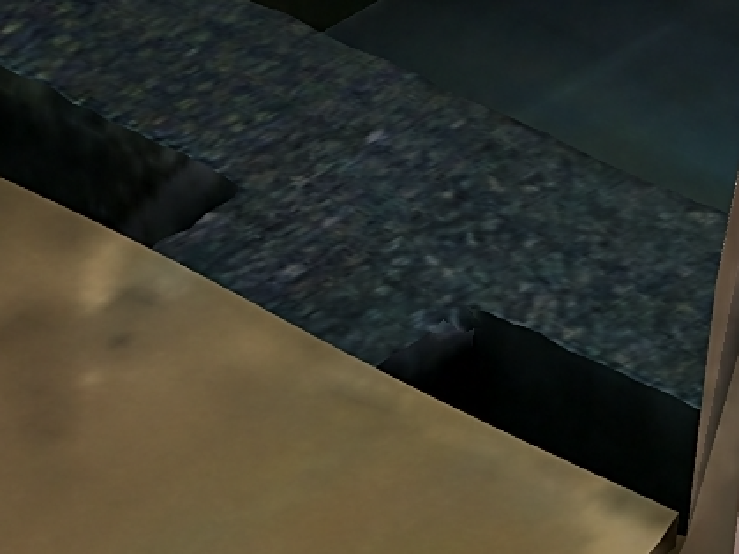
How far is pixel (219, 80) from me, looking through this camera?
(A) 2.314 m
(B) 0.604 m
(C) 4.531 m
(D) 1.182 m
B
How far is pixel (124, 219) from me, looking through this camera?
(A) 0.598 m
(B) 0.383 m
A
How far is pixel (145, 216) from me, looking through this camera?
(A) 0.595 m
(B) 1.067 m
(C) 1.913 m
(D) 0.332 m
A
